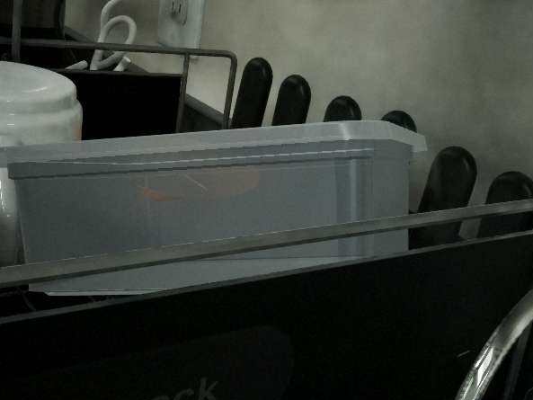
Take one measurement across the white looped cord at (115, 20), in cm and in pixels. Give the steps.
True size ≈ 2.9 cm
Endpoints: (100, 20), (134, 22)
Size in the image = √((134 - 100)² + (22 - 20)²) = 34 px
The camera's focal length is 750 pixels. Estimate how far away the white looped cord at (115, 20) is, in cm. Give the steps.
Depth = focal length × true size / size in the image = 750 × 2.9 / 34 = 64.0 cm
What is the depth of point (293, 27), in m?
0.53
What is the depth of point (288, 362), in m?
0.26
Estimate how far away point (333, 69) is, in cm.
50.3
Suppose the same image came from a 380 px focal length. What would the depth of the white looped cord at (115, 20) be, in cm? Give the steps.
Depth = focal length × true size / size in the image = 380 × 2.9 / 34 = 32.4 cm
